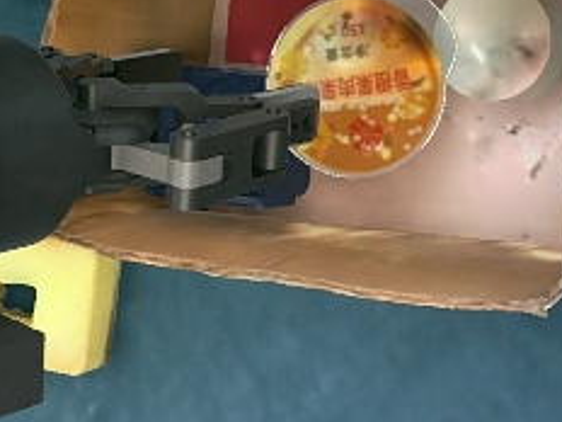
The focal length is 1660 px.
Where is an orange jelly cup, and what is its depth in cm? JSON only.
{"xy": [352, 61], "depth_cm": 75.5}
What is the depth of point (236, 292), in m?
0.860
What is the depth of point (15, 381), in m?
0.545
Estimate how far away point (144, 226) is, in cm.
75.3
